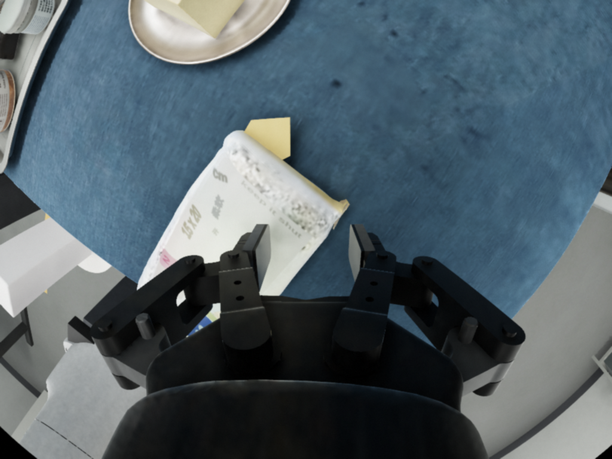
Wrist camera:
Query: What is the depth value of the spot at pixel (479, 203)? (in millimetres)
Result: Estimated at 212 mm.
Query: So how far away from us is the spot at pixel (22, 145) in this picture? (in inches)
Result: About 8.0 in.
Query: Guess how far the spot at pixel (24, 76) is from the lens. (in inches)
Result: 6.7 in, roughly.
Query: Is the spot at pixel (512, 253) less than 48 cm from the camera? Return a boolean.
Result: true
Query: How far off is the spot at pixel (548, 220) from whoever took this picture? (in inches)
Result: Looks like 8.4 in.
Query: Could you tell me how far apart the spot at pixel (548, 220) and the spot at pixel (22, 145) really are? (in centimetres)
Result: It comes to 58.4 cm.
